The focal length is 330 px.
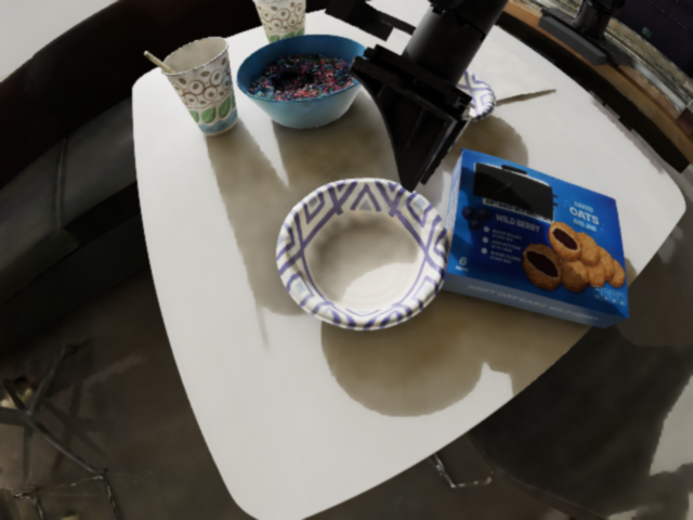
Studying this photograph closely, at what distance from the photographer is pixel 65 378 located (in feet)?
3.133

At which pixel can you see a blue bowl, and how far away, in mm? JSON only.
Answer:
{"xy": [324, 114], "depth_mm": 368}

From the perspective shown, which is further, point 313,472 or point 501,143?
point 501,143

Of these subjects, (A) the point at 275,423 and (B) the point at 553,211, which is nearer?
(A) the point at 275,423

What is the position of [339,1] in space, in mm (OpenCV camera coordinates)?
(-6, -223, 225)

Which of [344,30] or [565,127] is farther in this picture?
[344,30]

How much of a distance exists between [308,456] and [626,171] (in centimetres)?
56.3

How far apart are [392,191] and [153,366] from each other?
43.07 inches

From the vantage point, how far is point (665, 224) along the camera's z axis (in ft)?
1.068

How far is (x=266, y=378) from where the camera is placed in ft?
0.876

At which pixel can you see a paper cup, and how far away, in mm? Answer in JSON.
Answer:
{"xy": [210, 92], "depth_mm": 336}

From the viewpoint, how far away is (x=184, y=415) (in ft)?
3.033

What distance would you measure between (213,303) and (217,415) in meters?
0.105

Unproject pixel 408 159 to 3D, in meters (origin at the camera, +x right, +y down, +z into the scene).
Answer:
(0.054, -0.087, 0.275)

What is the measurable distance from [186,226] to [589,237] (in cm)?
42.9

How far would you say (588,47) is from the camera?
1.258ft

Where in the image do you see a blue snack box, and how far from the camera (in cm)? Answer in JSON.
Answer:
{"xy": [494, 257], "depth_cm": 26.6}

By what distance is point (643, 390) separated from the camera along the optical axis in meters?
0.396

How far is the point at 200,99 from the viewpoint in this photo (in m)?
0.338

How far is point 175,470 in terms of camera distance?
0.839m
